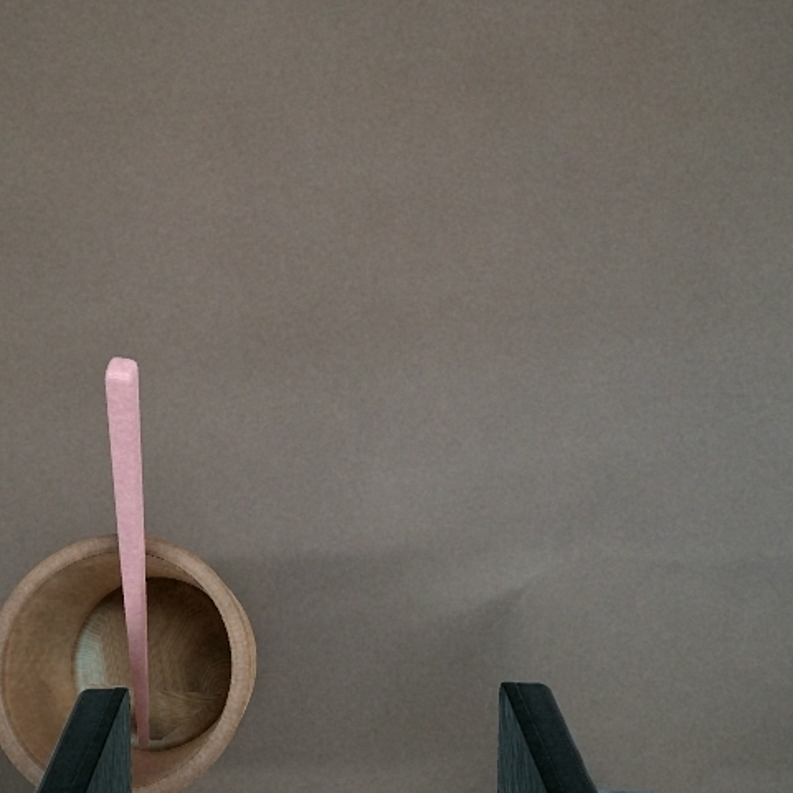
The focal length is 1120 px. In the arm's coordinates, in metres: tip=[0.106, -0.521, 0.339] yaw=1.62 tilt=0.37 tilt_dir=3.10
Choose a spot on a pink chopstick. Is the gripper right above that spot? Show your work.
Pink chopstick: at (132, 565)
Where the gripper would land: (286, 679)
Gap right in the picture ≈ -0.048 m
Gap up in the picture ≈ 0.037 m
Picture right, in the arm's axes = (cos(yaw), sin(yaw)) = (cos(1.62), sin(1.62)) = (-0.049, 0.999)
Picture up, in the arm's axes = (-sin(yaw), cos(yaw)) = (-0.999, -0.049)
Move = gap right * picture right + gap up * picture up = -0.048 * (-0.049, 0.999) + 0.037 * (-0.999, -0.049) = (-0.035, -0.050) m
Goal = tip + move = (0.106, -0.521) + (-0.035, -0.050) = (0.071, -0.571) m
Distance to move = sqrt((-0.035)^2 + (-0.050)^2) = 0.061 m
Lined up (within 0.02 m)? 0.061 >= 0.02, so no
